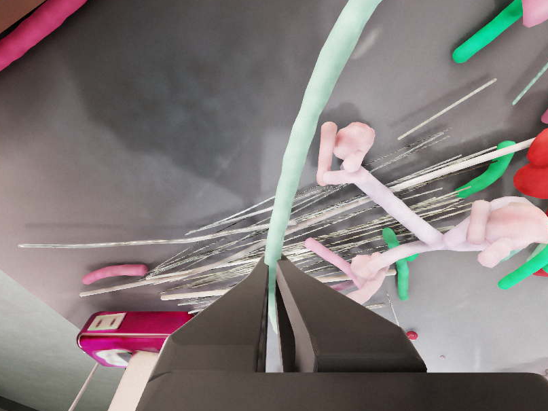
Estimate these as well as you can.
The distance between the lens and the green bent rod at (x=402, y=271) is 6.8 inches.
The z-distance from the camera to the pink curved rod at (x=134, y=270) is 6.9 inches.
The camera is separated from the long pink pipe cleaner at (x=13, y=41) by 3.5 inches.
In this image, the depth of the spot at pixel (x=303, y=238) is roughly 6.5 inches.
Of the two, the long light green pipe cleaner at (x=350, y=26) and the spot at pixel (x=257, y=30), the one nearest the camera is the long light green pipe cleaner at (x=350, y=26).
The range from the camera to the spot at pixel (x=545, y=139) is 4.2 inches.
